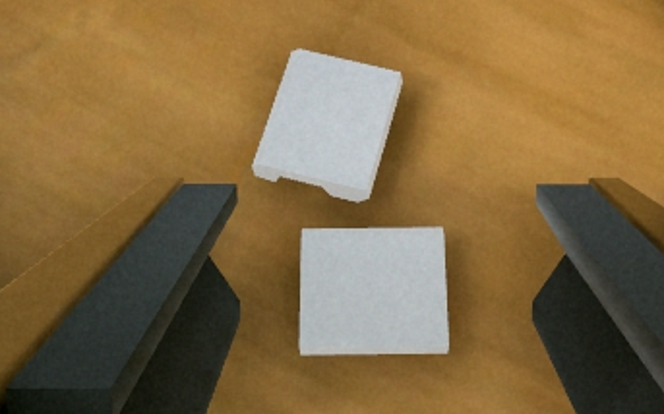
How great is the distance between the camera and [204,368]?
0.370ft

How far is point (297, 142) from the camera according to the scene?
0.154 meters

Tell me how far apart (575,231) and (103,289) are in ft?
0.173

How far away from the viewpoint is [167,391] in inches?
3.95

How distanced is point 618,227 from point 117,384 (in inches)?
2.51

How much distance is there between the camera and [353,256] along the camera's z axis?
147mm

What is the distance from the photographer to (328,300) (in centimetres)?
14.4

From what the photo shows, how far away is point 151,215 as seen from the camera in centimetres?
11.6

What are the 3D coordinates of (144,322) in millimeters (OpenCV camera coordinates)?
(-16, 10, 82)

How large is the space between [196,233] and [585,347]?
0.047 metres

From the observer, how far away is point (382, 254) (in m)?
0.146

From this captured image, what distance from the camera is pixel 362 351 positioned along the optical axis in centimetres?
14.3

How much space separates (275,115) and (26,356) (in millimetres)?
87

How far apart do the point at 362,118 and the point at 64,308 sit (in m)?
0.080

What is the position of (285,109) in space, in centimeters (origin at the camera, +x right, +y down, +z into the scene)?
(-0.8, -1.6, 15.6)

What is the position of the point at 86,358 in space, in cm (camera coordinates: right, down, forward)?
(-1.9, 1.2, 7.5)

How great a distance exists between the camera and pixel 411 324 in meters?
0.142
